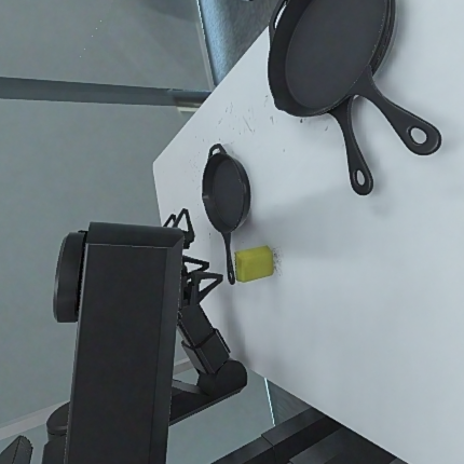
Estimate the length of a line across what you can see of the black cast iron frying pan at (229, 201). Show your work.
Real size: about 33.0 cm
Edges: (226, 153), (226, 274)
Size in pixels = 274 - 153 = 121 px
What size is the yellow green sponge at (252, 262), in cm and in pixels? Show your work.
Real size: about 7.1 cm
Edges: (250, 248), (256, 279)
Size in pixels = sqrt((256 - 250)^2 + (279 - 248)^2) = 32 px
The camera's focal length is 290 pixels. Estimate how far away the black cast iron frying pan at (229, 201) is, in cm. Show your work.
Distance = focal length * real size / size in pixels = 290 * 33.0 / 121 = 79.1 cm
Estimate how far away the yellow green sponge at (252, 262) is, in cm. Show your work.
Distance = focal length * real size / size in pixels = 290 * 7.1 / 32 = 64.3 cm
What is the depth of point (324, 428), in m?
0.67
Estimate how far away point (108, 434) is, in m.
0.23
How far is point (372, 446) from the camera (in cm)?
60.0
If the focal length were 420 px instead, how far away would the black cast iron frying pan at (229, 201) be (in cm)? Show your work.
Distance = focal length * real size / size in pixels = 420 * 33.0 / 121 = 114.5 cm
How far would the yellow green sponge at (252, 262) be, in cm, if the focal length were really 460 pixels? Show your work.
Distance = focal length * real size / size in pixels = 460 * 7.1 / 32 = 102.1 cm
